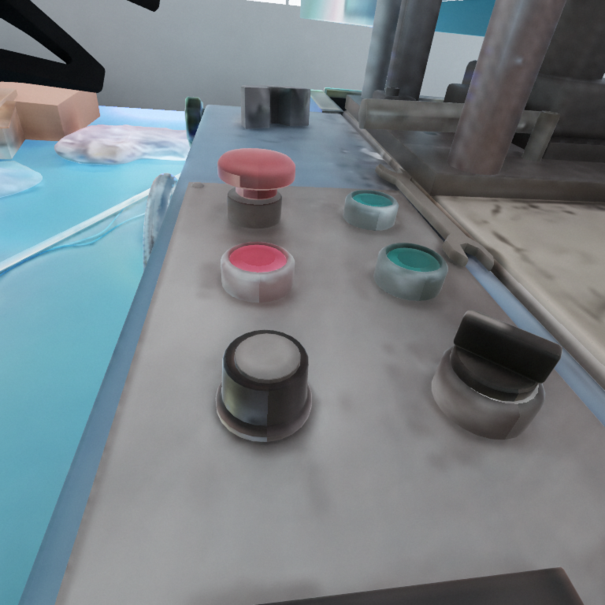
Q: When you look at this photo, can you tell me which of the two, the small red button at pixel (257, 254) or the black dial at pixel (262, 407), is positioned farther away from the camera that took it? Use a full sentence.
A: Comparing how far the small red button at pixel (257, 254) and the black dial at pixel (262, 407) are from the camera, the farther is the small red button.
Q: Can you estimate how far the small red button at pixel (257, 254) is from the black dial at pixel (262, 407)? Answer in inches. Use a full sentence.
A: A string stretched from the black dial at pixel (262, 407) to the small red button at pixel (257, 254) would measure 3.1 inches.
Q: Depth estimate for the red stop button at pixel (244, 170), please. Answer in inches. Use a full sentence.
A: The distance from the camera to the red stop button at pixel (244, 170) is 7.2 inches.
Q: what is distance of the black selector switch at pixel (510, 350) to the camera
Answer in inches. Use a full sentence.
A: The black selector switch at pixel (510, 350) is at a depth of 4.1 inches.
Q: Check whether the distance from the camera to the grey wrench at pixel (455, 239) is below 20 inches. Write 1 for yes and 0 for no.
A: 1
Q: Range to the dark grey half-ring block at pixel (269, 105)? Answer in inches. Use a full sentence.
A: The picture puts the dark grey half-ring block at pixel (269, 105) at a depth of 15.0 inches.
